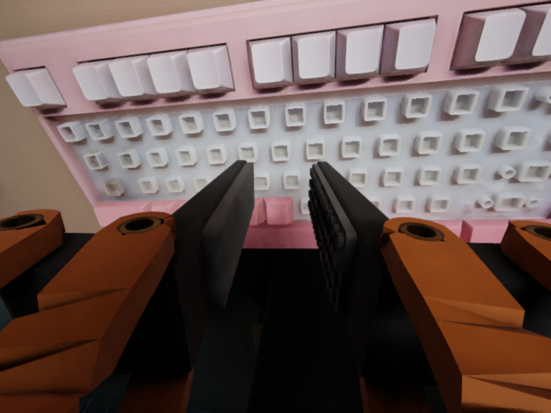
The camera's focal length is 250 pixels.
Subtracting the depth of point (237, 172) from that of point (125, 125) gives 5.7 cm.
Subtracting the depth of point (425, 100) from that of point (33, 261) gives -8.1 cm.
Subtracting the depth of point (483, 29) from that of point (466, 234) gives 5.8 cm.
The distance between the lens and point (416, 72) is 11.1 cm.
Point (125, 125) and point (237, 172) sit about 9.9 cm from each other.
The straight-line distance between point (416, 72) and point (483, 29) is 2.5 cm.
